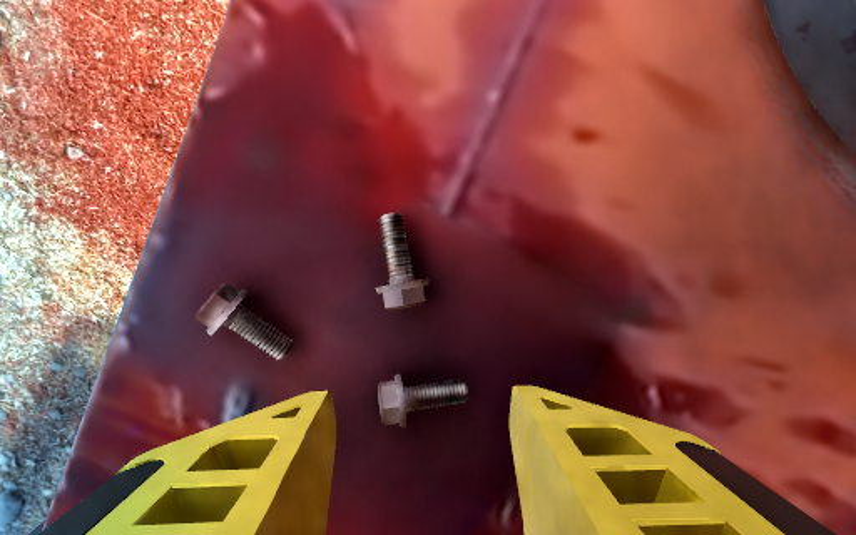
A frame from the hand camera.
Would the tool's pointing direction hit within 3 centimetres of the spot at pixel (489, 188)?
1. No
2. Yes

1

Left or right of the claw is the spot at pixel (759, 412)?
1. right
2. left

1

Distance of the bolt at pixel (398, 259) from the gripper fingertips?
1. 6 centimetres
2. 3 centimetres
3. 2 centimetres

2

What's the move from fingertips to the screw at pixel (213, 316), per gripper axis?
1. left by 5 centimetres, then down by 2 centimetres, then forward by 1 centimetre
2. right by 5 centimetres, then up by 2 centimetres, then forward by 1 centimetre
3. left by 5 centimetres, then up by 2 centimetres, then forward by 1 centimetre
4. right by 5 centimetres, then down by 2 centimetres, then forward by 1 centimetre

3

How far do you have to raise or lower the gripper, in its own frame, to point straight at the spot at pixel (759, 412)? Round it.

Down by 1 centimetre.

What lateral offset separates the spot at pixel (280, 371) from the gripper's fingertips?
1. left by 4 centimetres
2. right by 4 centimetres

1

Would the hand remain short of the spot at pixel (489, 188) following a 5 centimetres forward move along its axis?
1. Yes
2. No

2

